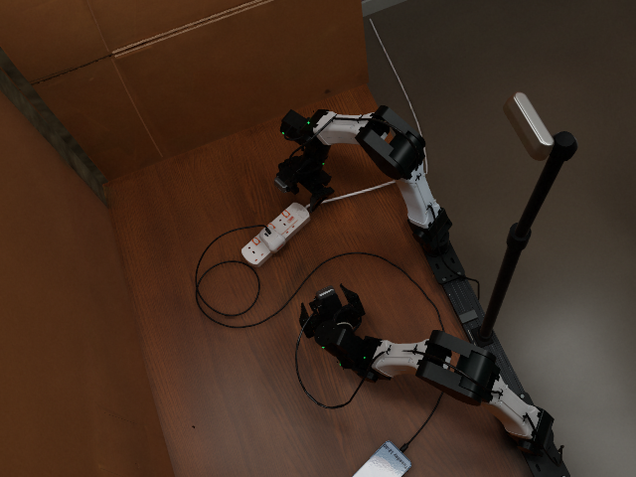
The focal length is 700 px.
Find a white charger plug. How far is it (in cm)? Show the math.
Location: (276, 243)
Endpoints: (262, 229), (281, 248)
Size in pixels = √((281 - 262)² + (248 - 229)²) = 27 px
Real size ≈ 6.8 cm
Depth = focal length · real size / size in pixels = 700 · 6.8 / 27 = 176.3 cm
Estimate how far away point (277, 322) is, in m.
1.72
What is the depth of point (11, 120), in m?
1.44
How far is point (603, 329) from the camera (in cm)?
235.0
